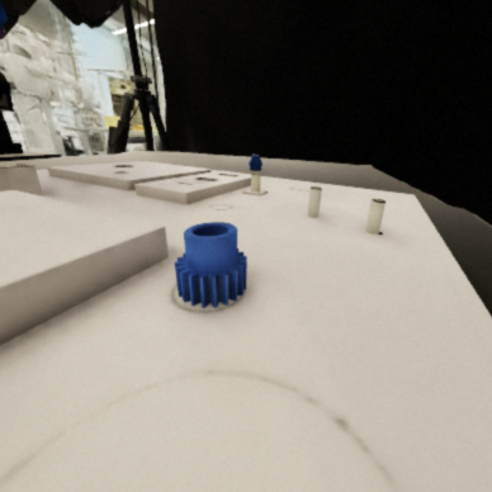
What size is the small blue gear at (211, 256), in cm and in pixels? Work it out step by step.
Real size ~ 2.5 cm
Opposite edges: (211, 222), (211, 303)
Size in the image = 303 - 222 = 81 px
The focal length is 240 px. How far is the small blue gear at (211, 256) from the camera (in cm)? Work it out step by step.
Distance = focal length * real size / size in the image = 240 * 2.5 / 81 = 7.4 cm
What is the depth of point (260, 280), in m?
0.09
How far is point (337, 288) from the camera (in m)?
0.08
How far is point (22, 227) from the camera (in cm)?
8.3
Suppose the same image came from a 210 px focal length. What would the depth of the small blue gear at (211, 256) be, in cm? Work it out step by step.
Distance = focal length * real size / size in the image = 210 * 2.5 / 81 = 6.5 cm
